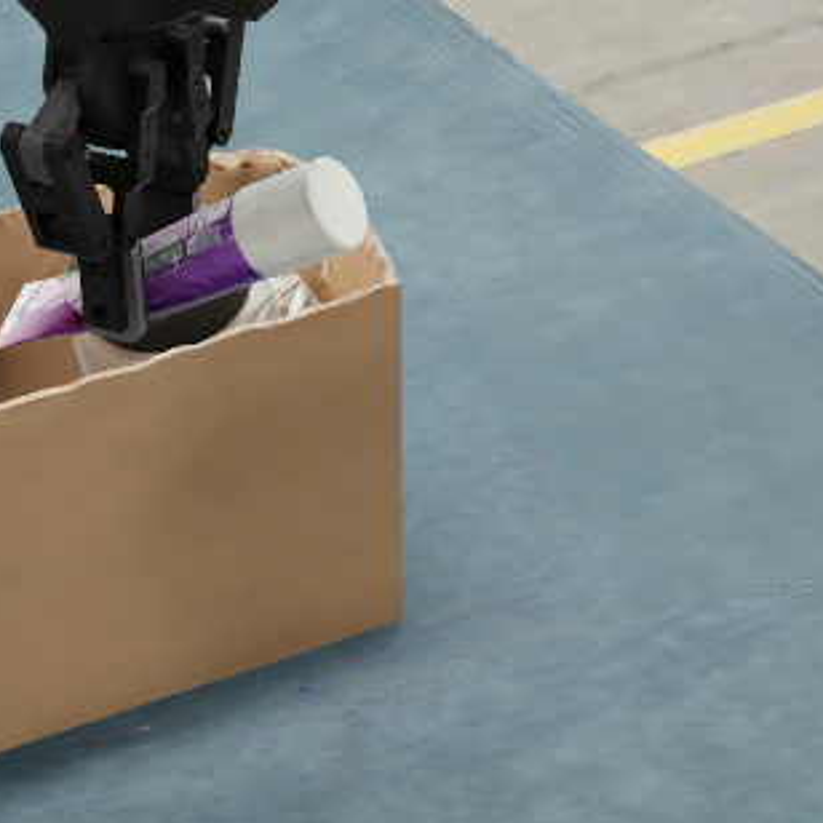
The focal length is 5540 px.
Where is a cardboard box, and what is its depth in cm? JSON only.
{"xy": [44, 541], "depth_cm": 208.7}
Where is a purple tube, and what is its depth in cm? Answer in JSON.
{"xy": [188, 252], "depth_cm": 190.6}
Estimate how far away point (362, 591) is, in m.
2.17
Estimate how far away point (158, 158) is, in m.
1.94
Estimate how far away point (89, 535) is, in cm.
209.6
